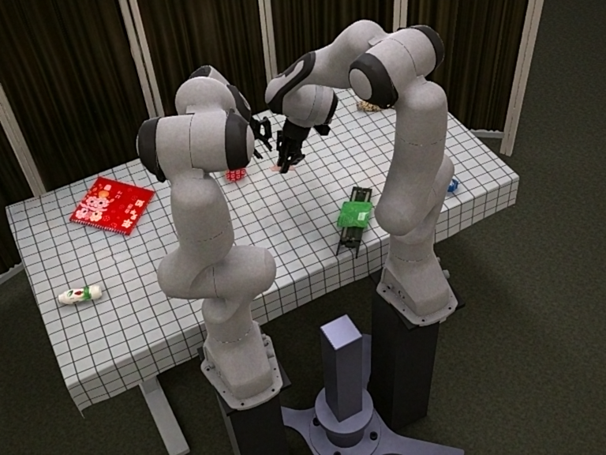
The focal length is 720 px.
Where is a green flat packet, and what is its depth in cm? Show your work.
Pixel: (345, 219)
Opposite edges: (340, 214), (369, 214)
Size in the image = 369 − 340 = 29 px
True size ≈ 8.3 cm
Depth = focal length × true size / size in the image = 720 × 8.3 / 29 = 206.1 cm
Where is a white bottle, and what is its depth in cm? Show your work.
Pixel: (84, 295)
Opposite edges: (57, 299), (100, 290)
Size in the image = √((100 − 57)² + (299 − 290)²) = 44 px
True size ≈ 11.5 cm
Depth = focal length × true size / size in the image = 720 × 11.5 / 44 = 188.2 cm
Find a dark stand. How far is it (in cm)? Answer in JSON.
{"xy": [349, 238], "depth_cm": 203.4}
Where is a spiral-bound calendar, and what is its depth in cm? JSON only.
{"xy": [116, 212], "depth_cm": 217.0}
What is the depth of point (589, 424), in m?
2.399
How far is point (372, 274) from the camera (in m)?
1.948
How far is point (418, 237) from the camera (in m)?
1.740
